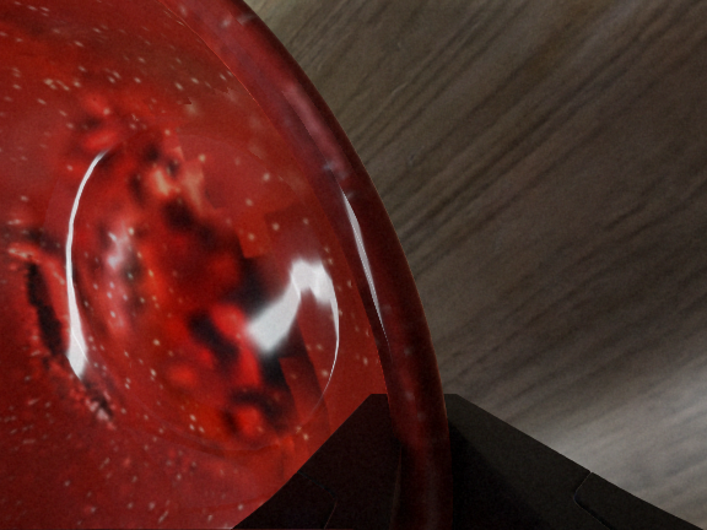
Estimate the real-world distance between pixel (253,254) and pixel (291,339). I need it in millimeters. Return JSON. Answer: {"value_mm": 20}
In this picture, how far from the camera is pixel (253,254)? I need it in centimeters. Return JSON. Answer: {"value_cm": 15.3}
